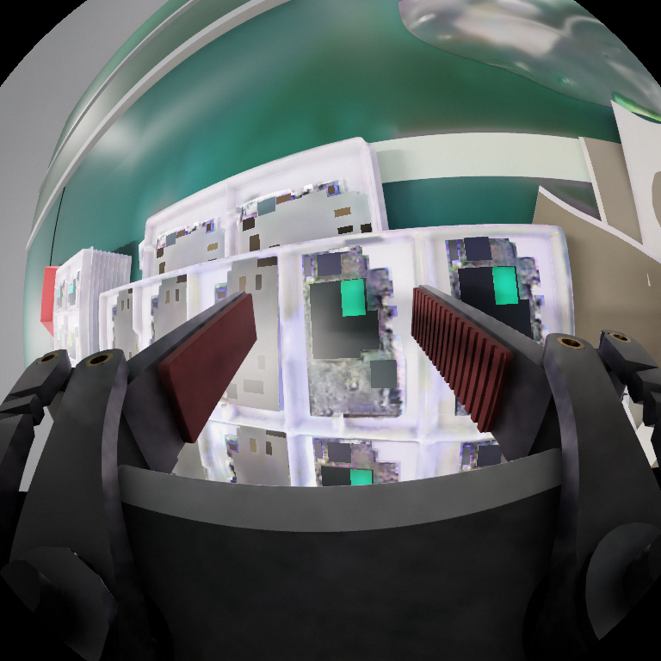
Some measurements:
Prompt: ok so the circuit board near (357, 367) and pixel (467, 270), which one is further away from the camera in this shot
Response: Measured from the camera, the farther of the circuit board near (357, 367) and pixel (467, 270) is the circuit board near (357, 367).

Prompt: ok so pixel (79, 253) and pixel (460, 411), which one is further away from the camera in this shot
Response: Measured from the camera, the farther of pixel (79, 253) and pixel (460, 411) is pixel (79, 253).

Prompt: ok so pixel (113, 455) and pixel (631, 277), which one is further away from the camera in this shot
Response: Measured from the camera, the farther of pixel (113, 455) and pixel (631, 277) is pixel (631, 277).

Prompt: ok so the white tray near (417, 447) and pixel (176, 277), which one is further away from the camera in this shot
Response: Measured from the camera, the farther of the white tray near (417, 447) and pixel (176, 277) is pixel (176, 277).

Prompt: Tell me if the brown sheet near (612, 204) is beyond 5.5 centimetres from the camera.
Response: Yes.

